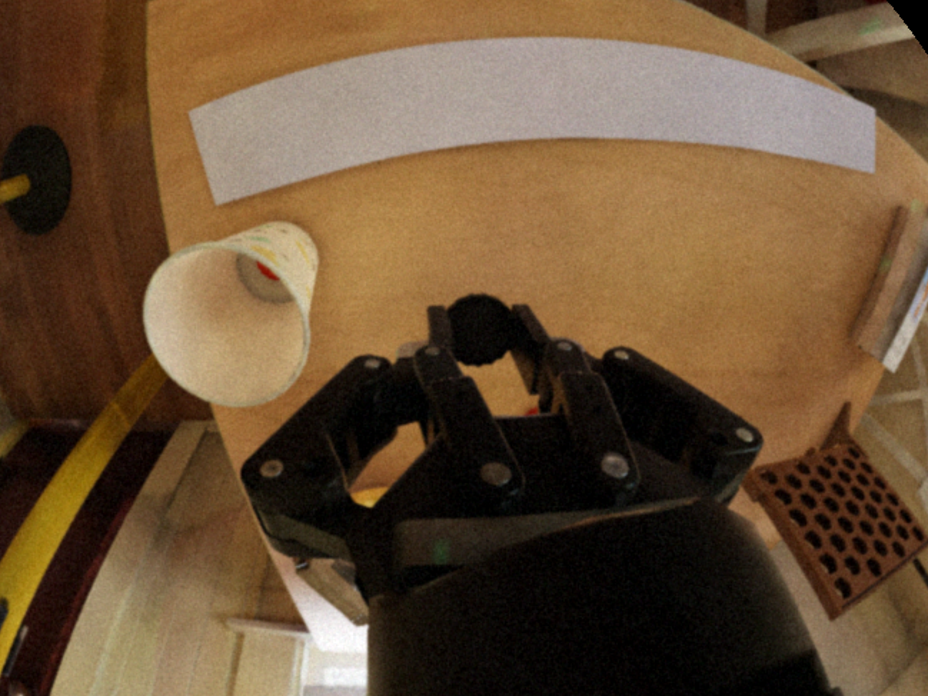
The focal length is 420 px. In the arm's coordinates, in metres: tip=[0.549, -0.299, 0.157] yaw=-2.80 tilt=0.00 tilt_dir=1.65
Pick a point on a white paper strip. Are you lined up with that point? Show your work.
White paper strip: pixel (659, 82)
Where the gripper would land: (447, 248)
Error right in the picture: about 0.152 m
Error up in the picture: about 0.134 m
Picture right, in the arm's axes = (cos(yaw), sin(yaw)) = (cos(-2.80), sin(-2.80)) = (-0.942, -0.335)
Picture up, in the arm's axes = (-sin(yaw), cos(yaw)) = (0.335, -0.942)
Move = error right * picture right + error up * picture up = 0.152 * (-0.942, -0.335) + 0.134 * (0.335, -0.942) = (-0.098, -0.177) m
Target = tip + move = (0.549, -0.299) + (-0.098, -0.177) = (0.451, -0.476) m
Distance to move = sqrt((-0.098)^2 + (-0.177)^2) = 0.202 m
Lined up (within 0.02 m)? 0.202 >= 0.02, so no
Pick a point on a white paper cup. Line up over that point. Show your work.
White paper cup: pixel (210, 295)
Where the gripper would land: (447, 248)
Error right in the picture: about -0.152 m
Error up in the picture: about -0.004 m
Picture right, in the arm's axes = (cos(yaw), sin(yaw)) = (cos(-2.80), sin(-2.80)) = (-0.942, -0.335)
Picture up, in the arm's axes = (-sin(yaw), cos(yaw)) = (0.335, -0.942)
Move = error right * picture right + error up * picture up = -0.152 * (-0.942, -0.335) + (-0.004) * (0.335, -0.942) = (0.142, 0.055) m
Target = tip + move = (0.549, -0.299) + (0.142, 0.055) = (0.691, -0.244) m
Distance to move = sqrt(0.142^2 + 0.055^2) = 0.152 m
Lined up to begin with (within 0.02 m)? 0.152 >= 0.02, so no
